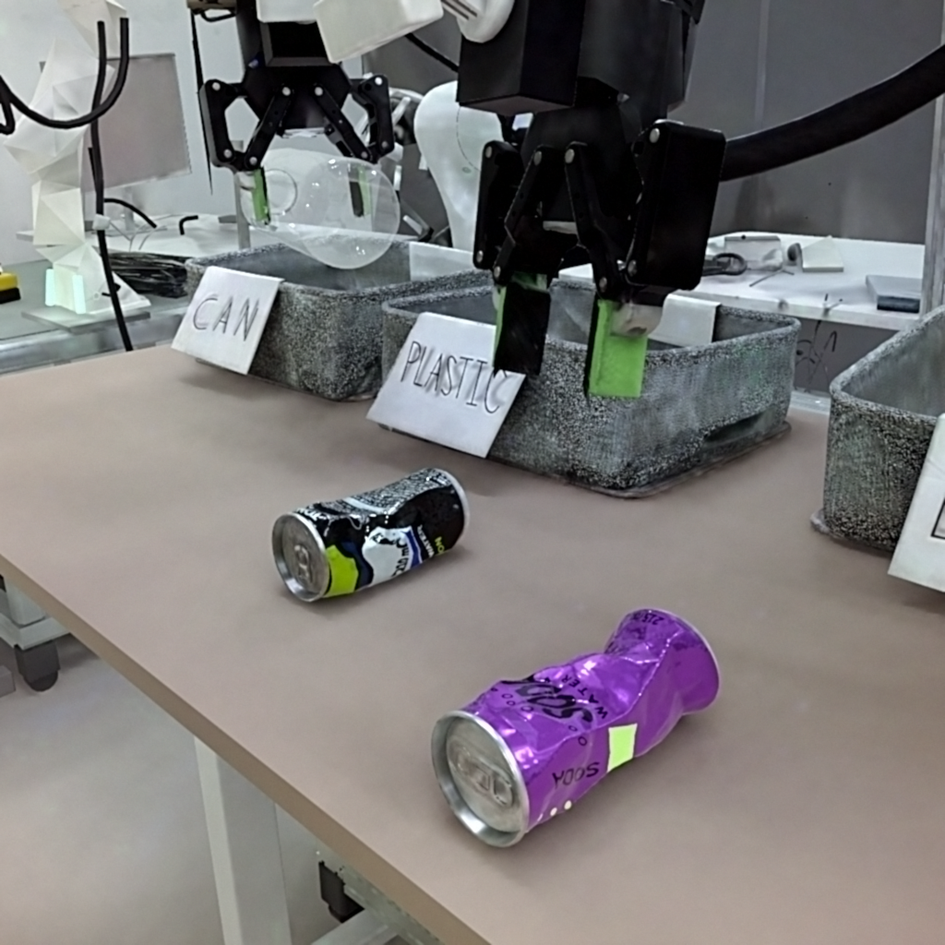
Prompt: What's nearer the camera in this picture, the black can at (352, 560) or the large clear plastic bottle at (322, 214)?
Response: The black can

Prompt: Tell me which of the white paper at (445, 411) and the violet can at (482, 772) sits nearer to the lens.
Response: The violet can

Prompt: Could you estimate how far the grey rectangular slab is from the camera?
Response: 147.6cm

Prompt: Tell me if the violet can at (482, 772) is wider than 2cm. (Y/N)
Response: Y

